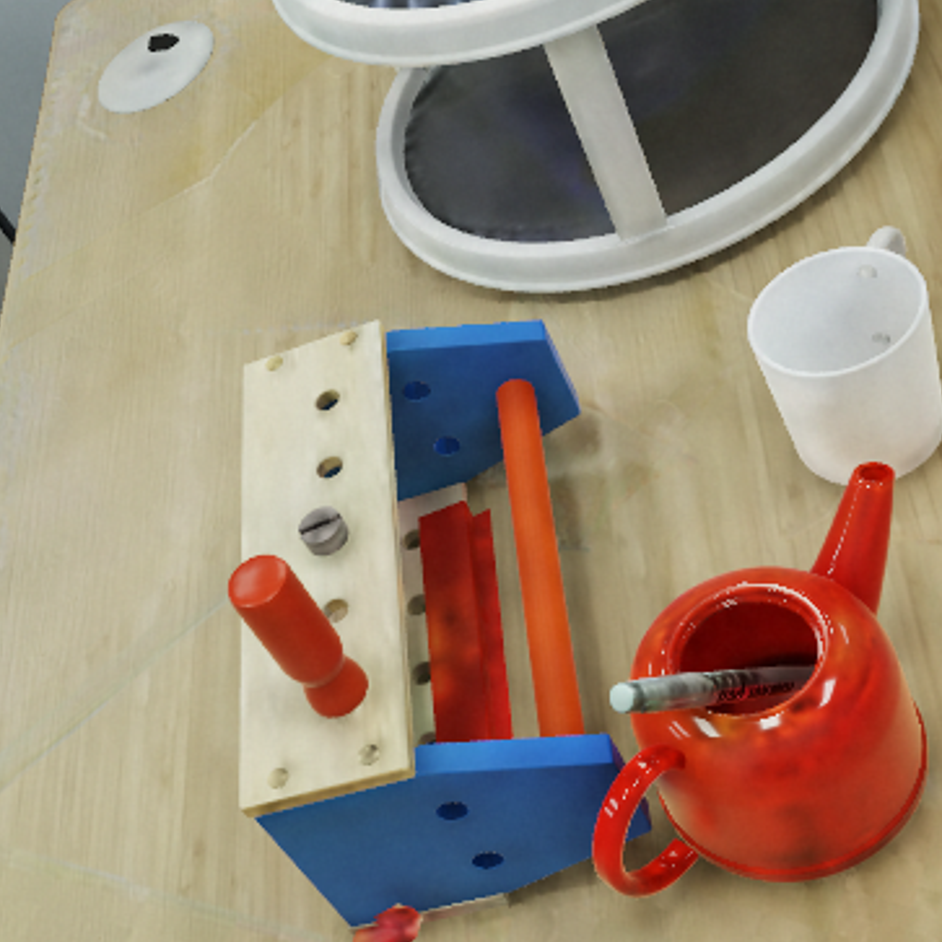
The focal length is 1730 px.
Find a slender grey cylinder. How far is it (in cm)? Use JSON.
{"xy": [730, 683], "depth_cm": 64.3}
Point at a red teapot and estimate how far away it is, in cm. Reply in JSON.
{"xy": [857, 720], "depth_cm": 62.5}
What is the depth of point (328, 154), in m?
1.096
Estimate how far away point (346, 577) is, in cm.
71.9
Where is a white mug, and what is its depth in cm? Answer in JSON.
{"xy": [836, 317], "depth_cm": 77.7}
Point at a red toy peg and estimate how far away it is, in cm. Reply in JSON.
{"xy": [310, 650], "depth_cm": 64.3}
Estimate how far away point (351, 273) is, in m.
1.018
